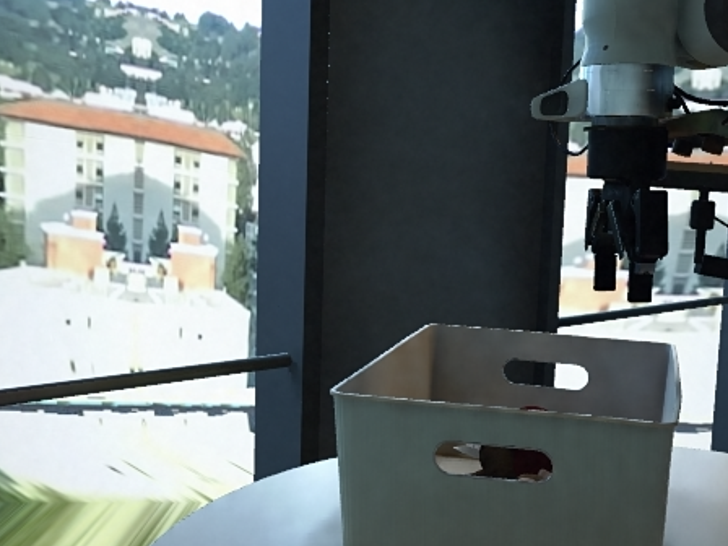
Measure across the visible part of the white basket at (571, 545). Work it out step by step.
Physical span ~ 27.6 cm
Edge pixels: (336, 433), (669, 477)
Span in the image = sqrt((669 - 336)**2 + (477 - 433)**2) = 336 px
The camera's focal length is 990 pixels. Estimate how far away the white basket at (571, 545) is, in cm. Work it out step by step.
Distance = focal length * physical span / span in the image = 990 * 27.6 / 336 = 81.3 cm
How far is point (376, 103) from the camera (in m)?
2.562
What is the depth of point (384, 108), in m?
2.584
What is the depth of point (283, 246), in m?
2.465
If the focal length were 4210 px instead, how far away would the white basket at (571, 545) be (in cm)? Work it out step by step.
Distance = focal length * physical span / span in the image = 4210 * 27.6 / 336 = 345.8 cm
